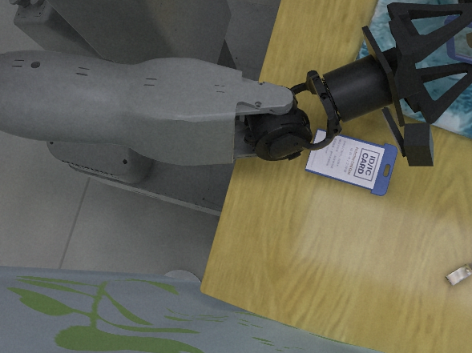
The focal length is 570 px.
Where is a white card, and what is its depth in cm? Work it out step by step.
Pixel: (334, 157)
Opposite edges: (339, 178), (351, 139)
Span in pixels = √((351 − 339)² + (178 − 139)²) = 41 px
Real span ≈ 5.3 cm
Distance from the camera = focal length × real span / span in pixels = 570 × 5.3 / 41 = 73.7 cm
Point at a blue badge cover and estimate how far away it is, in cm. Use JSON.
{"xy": [380, 182], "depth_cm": 71.4}
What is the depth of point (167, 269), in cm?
149.5
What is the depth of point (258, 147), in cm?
60.8
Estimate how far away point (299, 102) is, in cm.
76.9
